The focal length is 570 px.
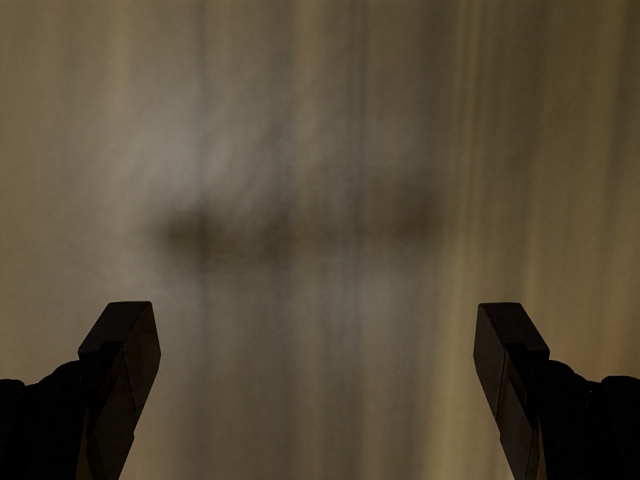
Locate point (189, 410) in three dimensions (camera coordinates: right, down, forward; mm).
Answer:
(-47, 62, 208)

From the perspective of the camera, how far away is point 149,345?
0.121 m

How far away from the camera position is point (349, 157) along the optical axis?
194 mm

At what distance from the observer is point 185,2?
0.181 metres

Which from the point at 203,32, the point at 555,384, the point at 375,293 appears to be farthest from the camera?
the point at 375,293

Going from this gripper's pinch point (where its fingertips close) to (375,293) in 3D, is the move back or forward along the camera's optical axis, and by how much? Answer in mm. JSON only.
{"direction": "forward", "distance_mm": 78}

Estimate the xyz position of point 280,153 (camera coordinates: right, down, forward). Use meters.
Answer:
(-0.013, -0.029, 0.192)

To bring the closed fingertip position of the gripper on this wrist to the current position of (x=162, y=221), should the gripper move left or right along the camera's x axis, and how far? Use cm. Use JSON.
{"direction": "left", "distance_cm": 5.3}

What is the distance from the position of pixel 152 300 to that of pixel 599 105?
6.62 inches

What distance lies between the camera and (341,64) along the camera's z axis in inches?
7.41

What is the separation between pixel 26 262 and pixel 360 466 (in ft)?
0.462

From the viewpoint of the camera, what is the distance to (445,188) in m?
0.199

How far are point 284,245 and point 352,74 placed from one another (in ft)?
0.203

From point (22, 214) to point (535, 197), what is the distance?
0.573 feet

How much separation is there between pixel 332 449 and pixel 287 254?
7.7 cm

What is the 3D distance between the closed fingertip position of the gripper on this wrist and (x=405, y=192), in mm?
85

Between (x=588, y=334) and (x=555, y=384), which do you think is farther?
(x=588, y=334)

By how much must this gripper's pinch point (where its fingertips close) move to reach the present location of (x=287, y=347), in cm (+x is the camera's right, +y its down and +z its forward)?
(-1.1, 1.9, 7.9)

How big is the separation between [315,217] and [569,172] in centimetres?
9.0

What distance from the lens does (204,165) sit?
191 mm

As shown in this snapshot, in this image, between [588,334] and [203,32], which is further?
[588,334]

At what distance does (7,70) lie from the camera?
0.594ft

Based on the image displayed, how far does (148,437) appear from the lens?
20.9cm

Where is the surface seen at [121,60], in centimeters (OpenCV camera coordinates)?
(-6.3, -5.7, 18.3)

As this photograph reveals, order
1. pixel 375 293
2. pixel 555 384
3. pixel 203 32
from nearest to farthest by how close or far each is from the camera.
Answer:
pixel 555 384, pixel 203 32, pixel 375 293

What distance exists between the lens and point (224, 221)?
19.5 centimetres
